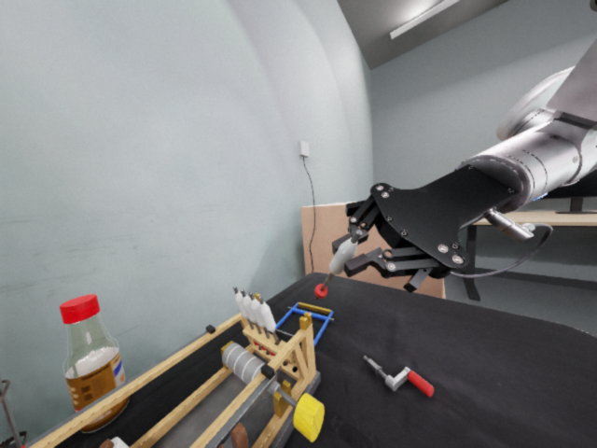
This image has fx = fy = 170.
> Compared with the spindle at (338, 267), is the yellow cylinder at (312, 415) closer to the camera? Return a boolean.
False
> Tell me the distance between the camera and the crank at (420, 383). (in inches) Number only.
9.2
> Camera-to-pixel (534, 385) range in inches? Number only.
9.2
> How far is the sauce bottle at (86, 326) from where the picture was taken in inches? Number only.
8.5
> What distance is pixel (3, 392) from the camera at in inches? Number only.
7.2
> Taking 20 inches as the threshold, is pixel (431, 325) beyond it from the camera? Return a boolean.
False
> How far back from the lens is pixel (596, 437) in inches? Number only.
7.1
